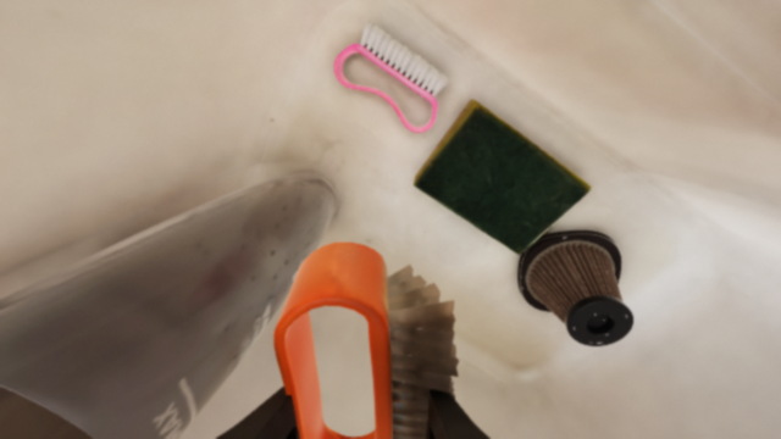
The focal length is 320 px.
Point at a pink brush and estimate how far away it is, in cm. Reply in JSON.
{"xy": [391, 62], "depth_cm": 23.1}
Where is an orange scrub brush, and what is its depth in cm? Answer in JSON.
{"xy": [403, 342], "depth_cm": 8.6}
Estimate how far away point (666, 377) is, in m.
0.268
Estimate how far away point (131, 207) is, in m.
0.176
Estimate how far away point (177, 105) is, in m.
0.162
